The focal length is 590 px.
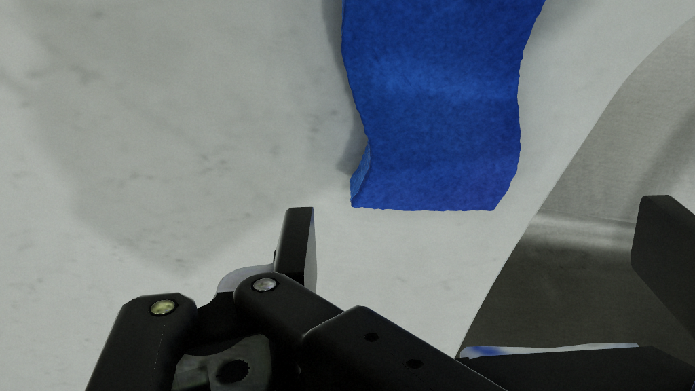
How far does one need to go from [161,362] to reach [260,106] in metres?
0.19

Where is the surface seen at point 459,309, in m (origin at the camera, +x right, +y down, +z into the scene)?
(0.071, 0.072, 0.371)

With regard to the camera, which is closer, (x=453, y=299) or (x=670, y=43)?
(x=453, y=299)

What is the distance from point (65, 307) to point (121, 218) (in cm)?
9.2

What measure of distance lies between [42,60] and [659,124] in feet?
1.80

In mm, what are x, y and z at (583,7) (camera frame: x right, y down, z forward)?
(97, -77, 240)

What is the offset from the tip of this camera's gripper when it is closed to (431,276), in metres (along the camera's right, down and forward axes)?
(0.016, 0.043, 0.180)

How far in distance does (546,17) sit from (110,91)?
19.1 centimetres

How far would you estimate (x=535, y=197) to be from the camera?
1.014 feet

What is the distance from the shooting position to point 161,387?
0.09m

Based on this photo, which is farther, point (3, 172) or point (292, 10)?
point (3, 172)

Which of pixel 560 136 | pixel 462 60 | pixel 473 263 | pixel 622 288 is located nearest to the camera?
pixel 462 60

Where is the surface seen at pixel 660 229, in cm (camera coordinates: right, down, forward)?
(7.7, 0.8, 14.4)

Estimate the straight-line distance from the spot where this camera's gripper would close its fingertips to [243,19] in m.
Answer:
0.13

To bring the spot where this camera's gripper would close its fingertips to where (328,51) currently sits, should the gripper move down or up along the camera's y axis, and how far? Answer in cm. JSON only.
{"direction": "up", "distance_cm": 6.7}

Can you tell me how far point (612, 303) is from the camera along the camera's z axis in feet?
2.05

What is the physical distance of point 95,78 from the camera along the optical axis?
0.845ft

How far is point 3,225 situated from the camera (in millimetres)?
315

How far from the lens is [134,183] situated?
0.30m

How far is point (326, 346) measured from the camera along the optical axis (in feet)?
0.29

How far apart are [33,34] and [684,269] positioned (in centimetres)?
24.9

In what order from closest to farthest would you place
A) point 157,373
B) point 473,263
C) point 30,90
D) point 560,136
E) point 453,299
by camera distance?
point 157,373 → point 30,90 → point 560,136 → point 473,263 → point 453,299

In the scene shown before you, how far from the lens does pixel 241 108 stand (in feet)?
0.88

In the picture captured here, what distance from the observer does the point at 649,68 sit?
1.754ft

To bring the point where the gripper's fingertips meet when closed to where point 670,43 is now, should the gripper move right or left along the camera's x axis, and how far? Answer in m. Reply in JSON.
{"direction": "right", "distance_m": 0.252}

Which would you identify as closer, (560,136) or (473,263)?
(560,136)

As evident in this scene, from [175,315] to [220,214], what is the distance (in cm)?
21.2
